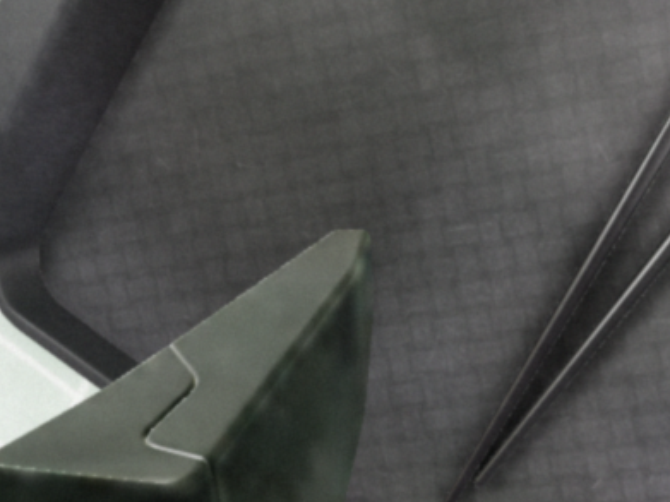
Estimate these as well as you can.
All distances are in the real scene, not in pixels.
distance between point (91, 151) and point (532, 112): 0.164 metres
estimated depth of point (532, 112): 0.303 metres
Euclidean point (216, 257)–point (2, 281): 0.082 metres
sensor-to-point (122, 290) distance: 0.367 metres
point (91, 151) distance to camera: 0.361 metres
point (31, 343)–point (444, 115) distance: 0.190 metres
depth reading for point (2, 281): 0.370 metres
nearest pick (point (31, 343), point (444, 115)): point (444, 115)
